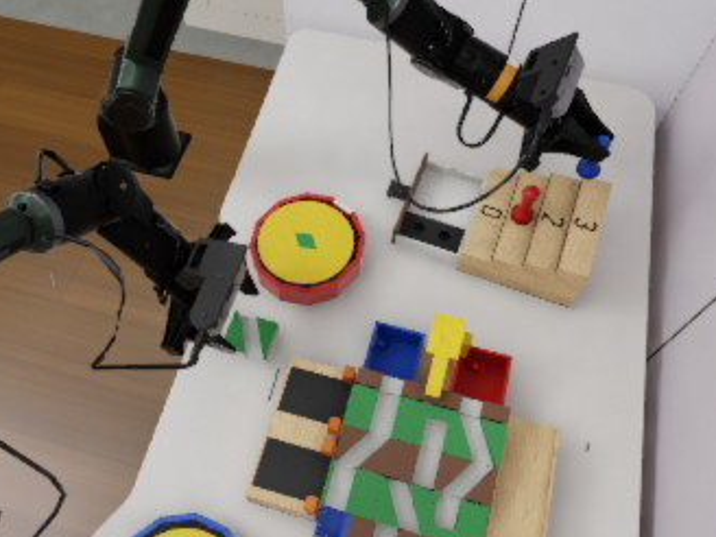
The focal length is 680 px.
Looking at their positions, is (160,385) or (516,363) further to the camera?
(160,385)

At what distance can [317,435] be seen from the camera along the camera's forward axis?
0.772 meters

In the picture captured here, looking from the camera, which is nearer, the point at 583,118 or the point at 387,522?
the point at 387,522

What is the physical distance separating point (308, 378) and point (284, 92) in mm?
489

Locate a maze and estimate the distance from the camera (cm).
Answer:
(295, 415), 78.2 cm

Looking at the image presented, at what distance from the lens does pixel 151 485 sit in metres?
0.781

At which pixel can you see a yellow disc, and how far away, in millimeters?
[300,228], 907 millimeters

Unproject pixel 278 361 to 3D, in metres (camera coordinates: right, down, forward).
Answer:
(-0.101, 0.117, 0.859)

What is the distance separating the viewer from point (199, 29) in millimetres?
2163

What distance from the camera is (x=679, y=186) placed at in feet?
3.215

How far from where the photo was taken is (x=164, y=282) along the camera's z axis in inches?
28.08

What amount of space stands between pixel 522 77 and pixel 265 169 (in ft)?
1.327

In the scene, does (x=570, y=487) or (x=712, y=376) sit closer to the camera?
(x=712, y=376)

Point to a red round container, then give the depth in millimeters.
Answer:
[332,284], 868 millimeters

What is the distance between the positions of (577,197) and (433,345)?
29.2 centimetres

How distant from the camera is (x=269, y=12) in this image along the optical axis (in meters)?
2.027

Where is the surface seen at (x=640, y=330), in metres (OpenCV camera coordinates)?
(0.362, 0.080, 0.895)

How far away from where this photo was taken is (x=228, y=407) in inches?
32.61

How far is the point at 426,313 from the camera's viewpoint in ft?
2.943

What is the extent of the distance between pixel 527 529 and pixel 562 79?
0.471m
